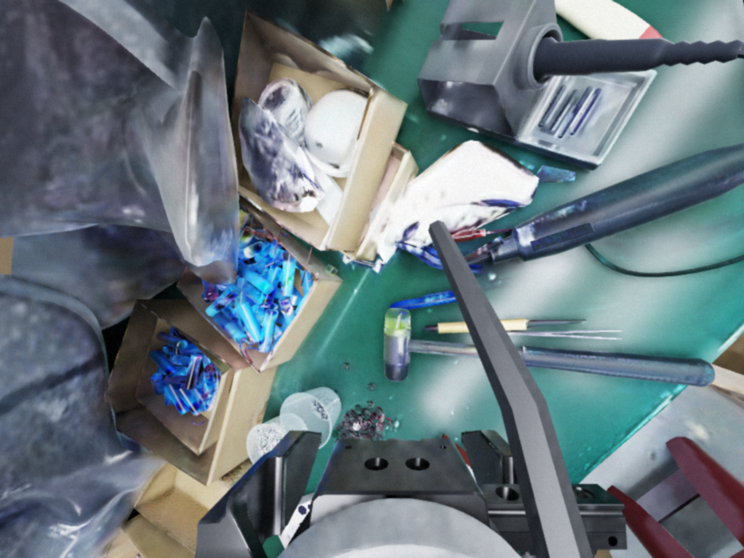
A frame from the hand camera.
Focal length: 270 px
The black electric screwdriver at (x=552, y=224) is located 21 centimetres from the end effector's fingertips.
In image space, the end effector points at the spot at (x=703, y=33) after moving up.
The distance separating the white crumpled sheet at (x=464, y=192) from the fingertips is 23 centimetres.
Depth-wise, along the approach, the spot at (x=558, y=6) lies in front of the fingers by 6 centimetres.
I need to move sideways to line up with the black handled mallet at (x=676, y=368), and the move is 24 centimetres to the right.
In the gripper's own frame, the black handled mallet at (x=676, y=368)'s up/down displacement from the approach line is 3 centimetres up.
Seen from the wrist camera, the spot at (x=558, y=6) sits off the gripper axis vertically, at 34 centimetres up.
The gap between the jaw tips and the spot at (x=193, y=418) is about 41 centimetres.
